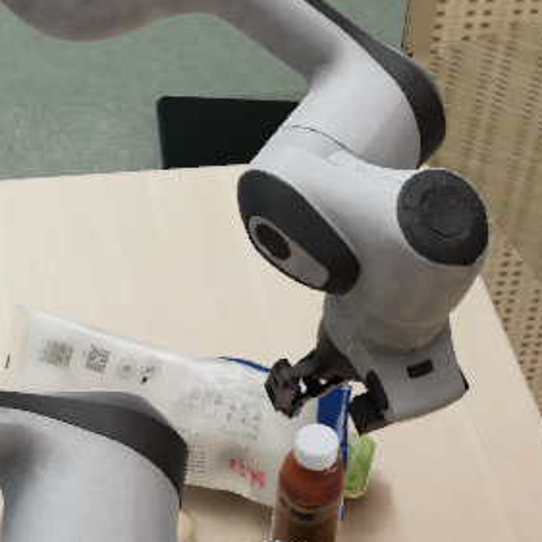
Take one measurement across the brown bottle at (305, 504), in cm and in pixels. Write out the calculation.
Real span ≈ 6.2 cm
Edges: (274, 499), (340, 510)
Apparent span = √((340 − 274)² + (510 − 499)²) = 67 px
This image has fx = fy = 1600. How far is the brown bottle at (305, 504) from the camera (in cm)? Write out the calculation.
Distance from the camera = focal length × real span ÷ apparent span = 1600 × 6.2 ÷ 67 = 148.1 cm
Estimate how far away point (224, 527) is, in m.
1.571
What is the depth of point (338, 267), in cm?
110.9
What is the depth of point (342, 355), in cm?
123.3
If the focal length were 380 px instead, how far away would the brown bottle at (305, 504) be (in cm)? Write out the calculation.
Distance from the camera = focal length × real span ÷ apparent span = 380 × 6.2 ÷ 67 = 35.2 cm
